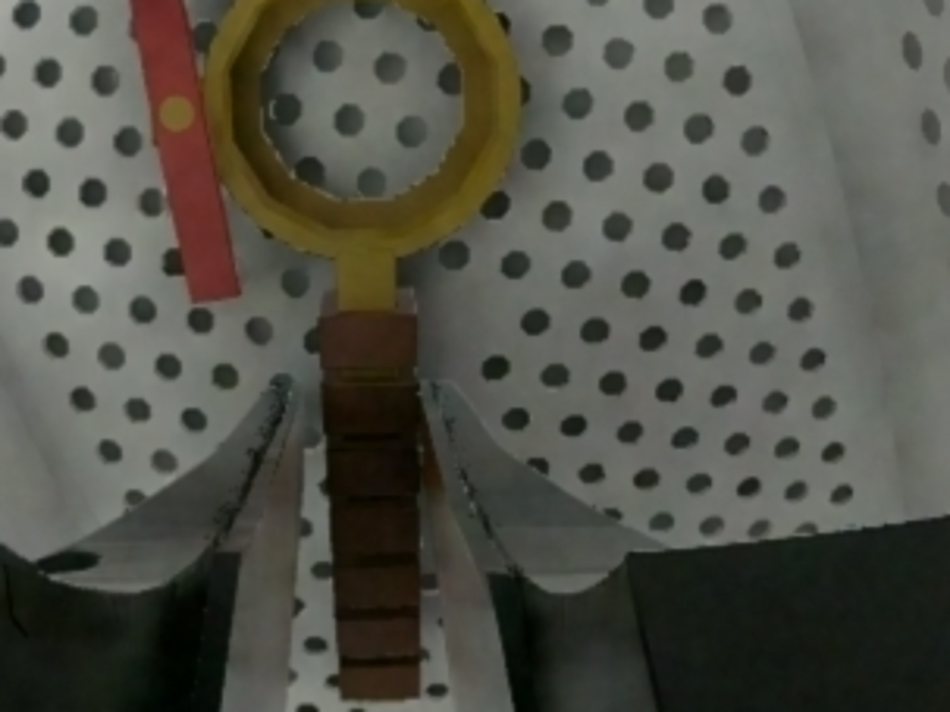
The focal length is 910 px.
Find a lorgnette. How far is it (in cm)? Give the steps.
Location: (377, 334)
Endpoints: (150, 132), (519, 120)
Span in pixels = √((519 - 150)² + (132 - 120)²) = 369 px
True span ≈ 5.5 cm
Distance from the camera = focal length · true span / span in pixels = 910 · 5.5 / 369 = 13.6 cm
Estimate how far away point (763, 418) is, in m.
0.165
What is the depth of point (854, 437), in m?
0.167
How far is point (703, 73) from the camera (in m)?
0.149
